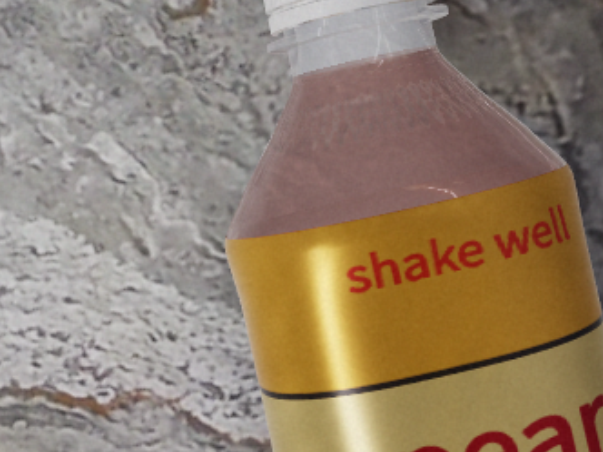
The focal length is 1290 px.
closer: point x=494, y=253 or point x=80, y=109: point x=494, y=253
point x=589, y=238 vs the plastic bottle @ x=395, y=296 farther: point x=589, y=238
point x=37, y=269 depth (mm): 264
